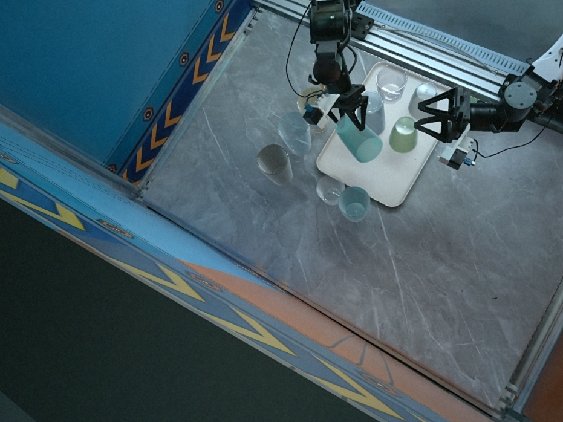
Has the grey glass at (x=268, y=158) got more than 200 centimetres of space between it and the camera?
No.
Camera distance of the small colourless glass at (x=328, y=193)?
127.5 centimetres.
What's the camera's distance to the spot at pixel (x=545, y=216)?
116.5 centimetres.
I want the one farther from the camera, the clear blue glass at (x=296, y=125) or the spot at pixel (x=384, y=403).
The clear blue glass at (x=296, y=125).
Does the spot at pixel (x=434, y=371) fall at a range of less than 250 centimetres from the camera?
Yes.
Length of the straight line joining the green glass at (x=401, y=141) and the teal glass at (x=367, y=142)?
14.1 centimetres.
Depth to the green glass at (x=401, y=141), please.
120.6 centimetres.
